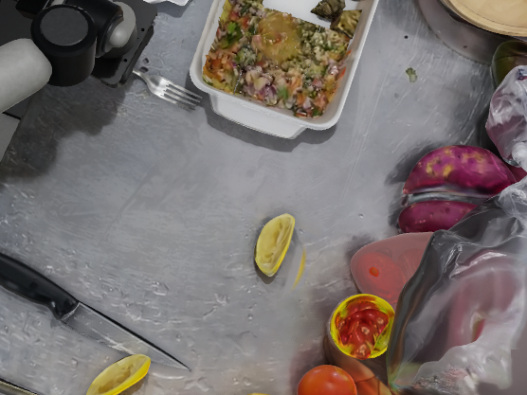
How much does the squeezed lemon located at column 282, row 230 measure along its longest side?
approximately 0.07 m
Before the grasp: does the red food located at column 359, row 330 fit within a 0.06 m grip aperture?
yep
